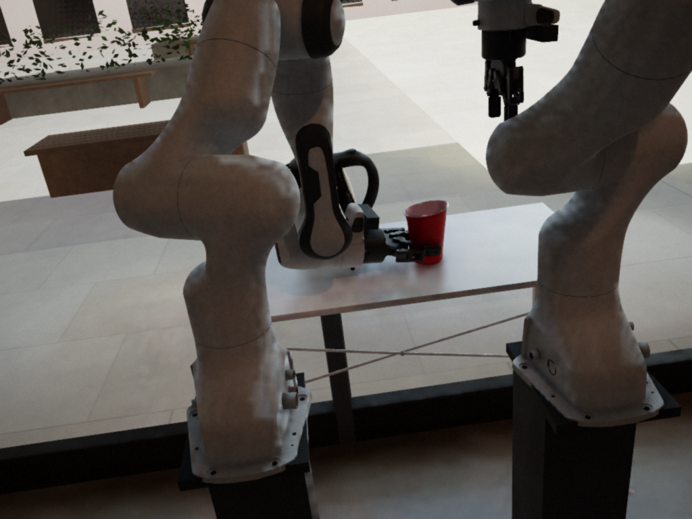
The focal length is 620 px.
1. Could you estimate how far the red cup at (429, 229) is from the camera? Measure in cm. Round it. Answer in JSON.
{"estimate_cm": 127}
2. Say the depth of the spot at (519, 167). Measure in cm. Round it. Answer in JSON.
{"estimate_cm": 76}
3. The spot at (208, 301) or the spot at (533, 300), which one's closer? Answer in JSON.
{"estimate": "spot at (208, 301)"}
